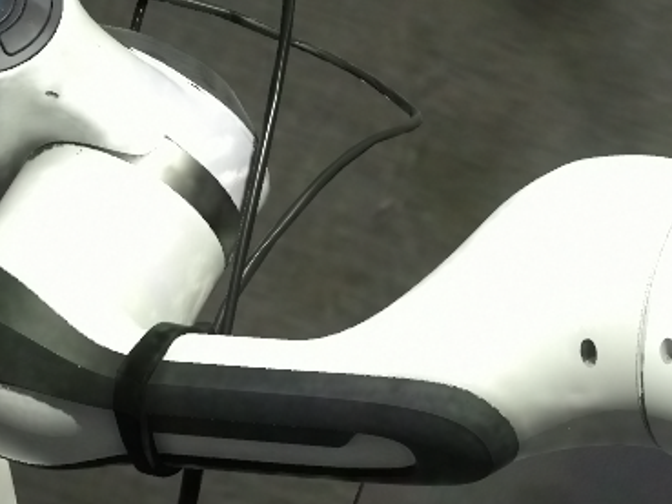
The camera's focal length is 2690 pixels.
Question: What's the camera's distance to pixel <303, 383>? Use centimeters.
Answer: Around 100.8 cm.

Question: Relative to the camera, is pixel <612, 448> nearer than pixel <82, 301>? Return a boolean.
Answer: False

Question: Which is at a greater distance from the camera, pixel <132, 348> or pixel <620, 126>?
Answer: Pixel <620, 126>.

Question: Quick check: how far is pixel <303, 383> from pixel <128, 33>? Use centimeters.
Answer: Around 20.7 cm.

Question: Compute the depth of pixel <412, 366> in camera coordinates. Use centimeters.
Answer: Around 99.4 cm.

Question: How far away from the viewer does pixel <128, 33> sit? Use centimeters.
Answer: Around 114.0 cm.

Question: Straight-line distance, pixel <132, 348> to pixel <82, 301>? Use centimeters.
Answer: Around 3.1 cm.

